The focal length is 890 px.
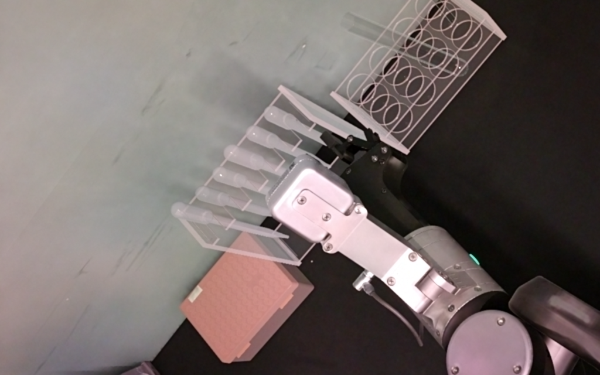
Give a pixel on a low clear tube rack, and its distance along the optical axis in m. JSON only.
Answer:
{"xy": [396, 102], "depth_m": 0.902}

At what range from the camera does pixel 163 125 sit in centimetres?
75.8

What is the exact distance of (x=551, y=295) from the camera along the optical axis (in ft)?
1.749

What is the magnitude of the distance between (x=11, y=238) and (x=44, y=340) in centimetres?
16.9

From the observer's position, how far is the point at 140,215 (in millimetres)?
823

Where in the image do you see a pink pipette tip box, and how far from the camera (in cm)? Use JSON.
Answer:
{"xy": [256, 298], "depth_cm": 91.6}

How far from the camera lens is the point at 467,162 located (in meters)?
0.894

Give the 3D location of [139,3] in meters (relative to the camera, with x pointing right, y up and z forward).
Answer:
(-0.117, 0.133, 0.645)

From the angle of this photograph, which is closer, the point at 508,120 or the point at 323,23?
the point at 323,23

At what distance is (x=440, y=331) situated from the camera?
587 millimetres

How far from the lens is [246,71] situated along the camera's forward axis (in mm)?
789

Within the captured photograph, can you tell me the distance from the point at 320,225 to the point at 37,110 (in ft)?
0.772

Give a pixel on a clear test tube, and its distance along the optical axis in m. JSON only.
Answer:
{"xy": [425, 53], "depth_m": 0.844}

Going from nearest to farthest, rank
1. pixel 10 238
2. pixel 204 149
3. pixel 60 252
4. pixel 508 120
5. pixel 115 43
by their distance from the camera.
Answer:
pixel 115 43 < pixel 10 238 < pixel 60 252 < pixel 204 149 < pixel 508 120

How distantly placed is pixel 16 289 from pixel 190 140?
198mm

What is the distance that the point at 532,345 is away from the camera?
524 mm

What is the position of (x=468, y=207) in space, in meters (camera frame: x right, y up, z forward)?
(0.168, -0.020, 0.886)

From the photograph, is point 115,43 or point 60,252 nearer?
point 115,43

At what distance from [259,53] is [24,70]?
0.773 ft

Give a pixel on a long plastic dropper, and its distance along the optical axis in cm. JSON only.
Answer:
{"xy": [208, 218], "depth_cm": 79.6}

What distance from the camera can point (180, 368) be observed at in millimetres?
1008
